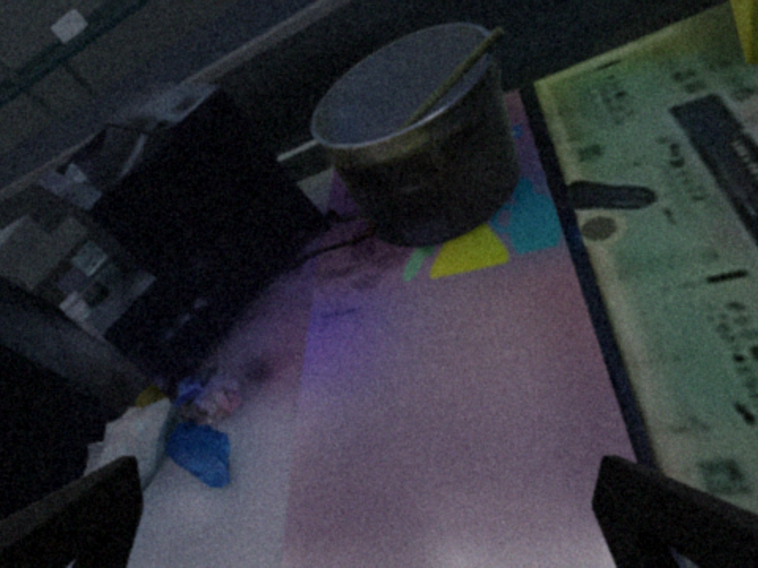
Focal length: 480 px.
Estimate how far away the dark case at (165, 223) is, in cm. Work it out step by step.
True size ≈ 20.4 cm
Edges: (72, 321), (255, 130)
Size in the image = √((255 − 72)² + (321 − 130)²) = 265 px
Distance from the camera = focal length × true size ÷ size in the image = 480 × 20.4 ÷ 265 = 37.0 cm
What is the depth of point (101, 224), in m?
0.320
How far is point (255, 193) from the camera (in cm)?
38.1
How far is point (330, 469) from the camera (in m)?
0.282
